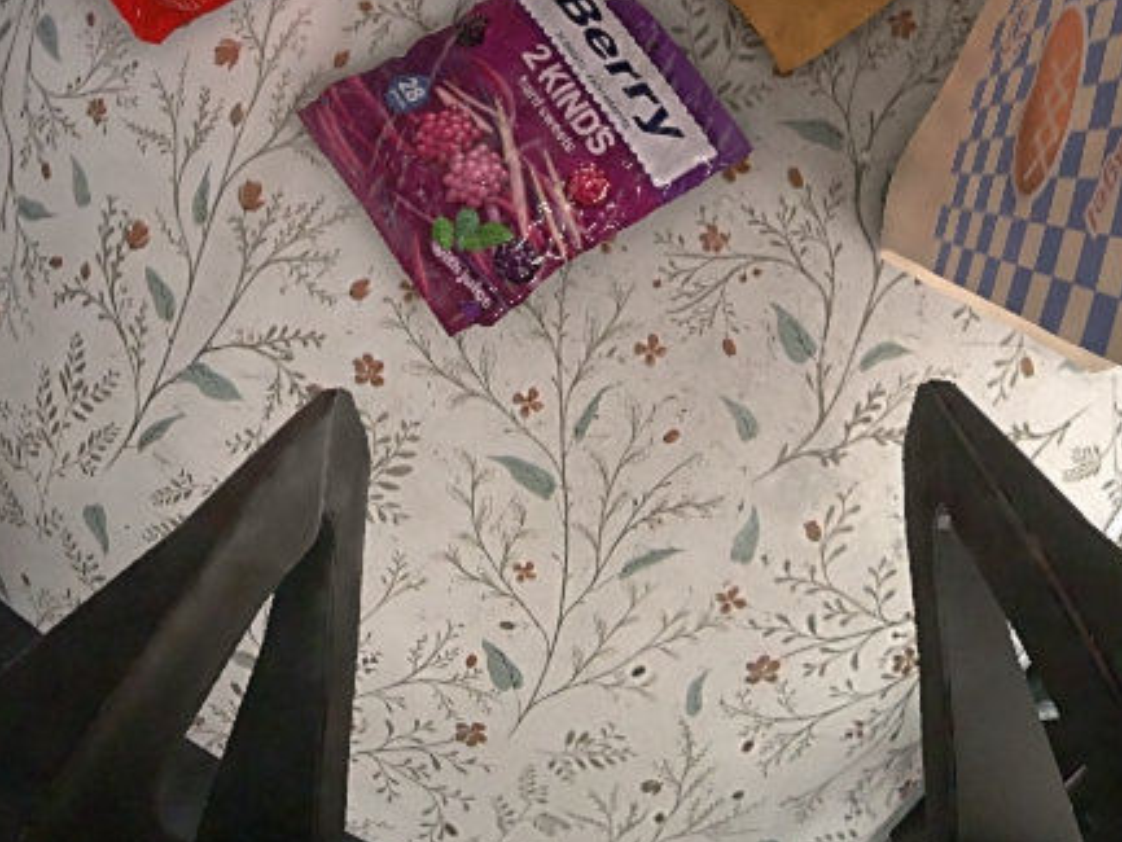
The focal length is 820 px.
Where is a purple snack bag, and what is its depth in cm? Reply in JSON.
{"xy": [475, 123], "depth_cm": 33.3}
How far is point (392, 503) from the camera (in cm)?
38.9
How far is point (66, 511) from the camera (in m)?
0.393
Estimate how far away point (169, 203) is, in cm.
36.7
